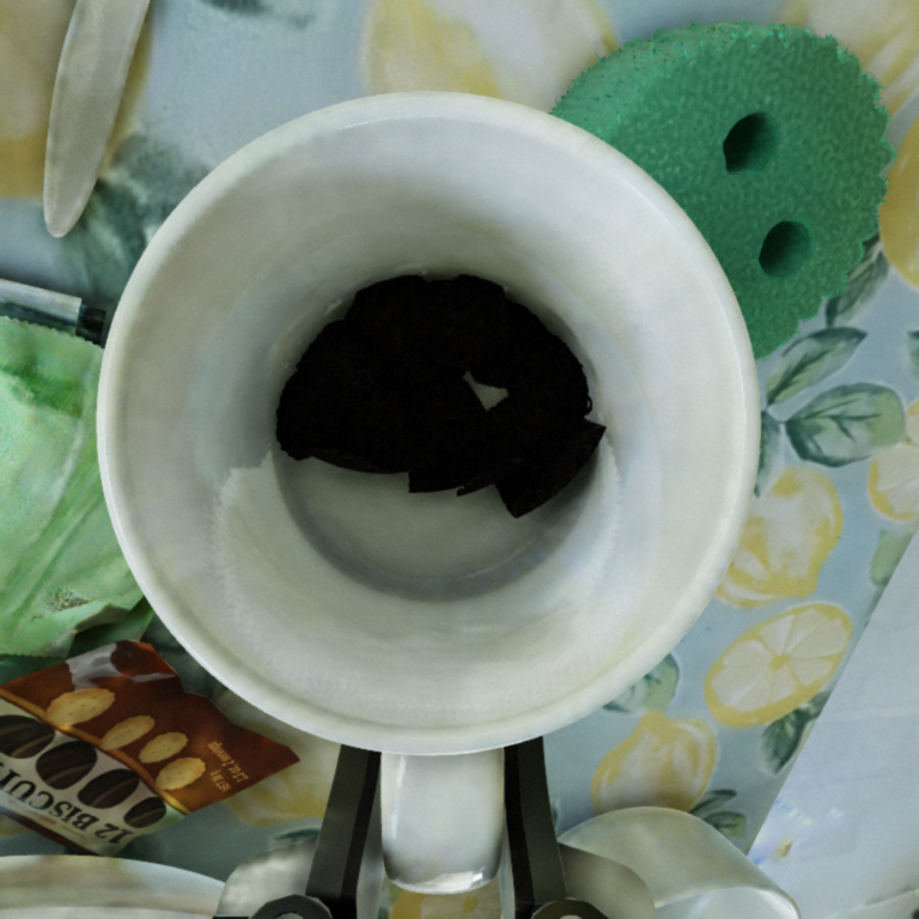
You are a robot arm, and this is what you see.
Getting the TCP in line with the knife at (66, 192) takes 96 mm to the left and 96 mm up.
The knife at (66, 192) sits 204 mm from the camera.
